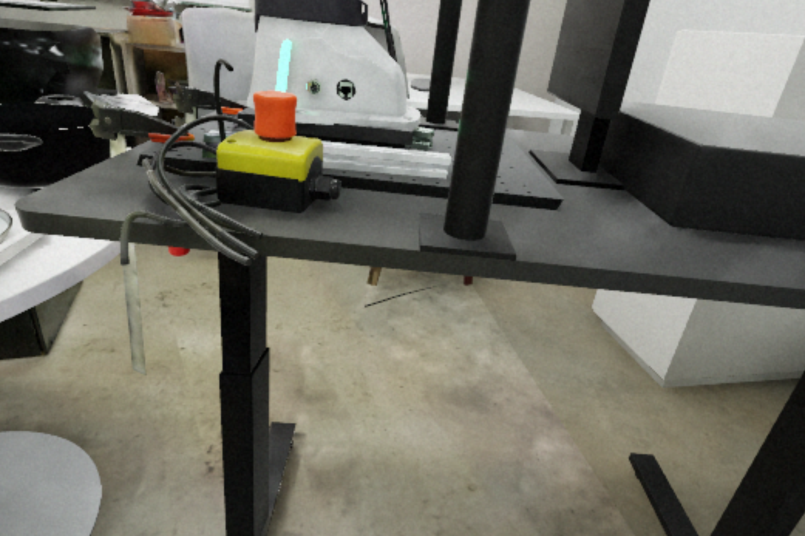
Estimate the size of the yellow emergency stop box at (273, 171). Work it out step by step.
Physical size ≈ 10.8 cm
Endpoints: (216, 164), (338, 179)
Apparent size = √((338 − 216)² + (179 − 164)²) = 123 px
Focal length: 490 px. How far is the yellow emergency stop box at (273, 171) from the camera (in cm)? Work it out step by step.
Depth = focal length × physical size / apparent size = 490 × 10.8 / 123 = 43.0 cm
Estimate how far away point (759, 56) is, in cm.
129.2
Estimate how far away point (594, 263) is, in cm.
41.3
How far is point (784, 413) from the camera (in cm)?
83.1
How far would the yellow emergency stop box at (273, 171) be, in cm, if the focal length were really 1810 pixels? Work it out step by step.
Depth = focal length × physical size / apparent size = 1810 × 10.8 / 123 = 158.9 cm
